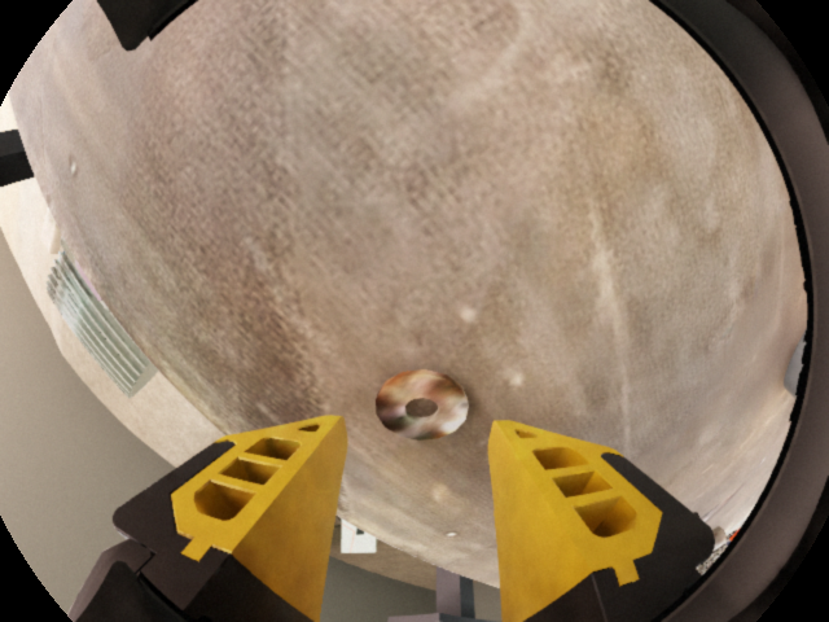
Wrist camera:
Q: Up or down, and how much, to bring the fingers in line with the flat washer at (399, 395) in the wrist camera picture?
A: 0.008m up
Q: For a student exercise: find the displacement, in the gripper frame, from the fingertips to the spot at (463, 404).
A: 0.015m right; 0.005m up; 0.008m forward
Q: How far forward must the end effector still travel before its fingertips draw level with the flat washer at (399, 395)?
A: approx. 0.008m
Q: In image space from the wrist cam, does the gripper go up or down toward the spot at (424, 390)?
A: up
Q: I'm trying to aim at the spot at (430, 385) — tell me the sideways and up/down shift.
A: 0.004m right; 0.013m up
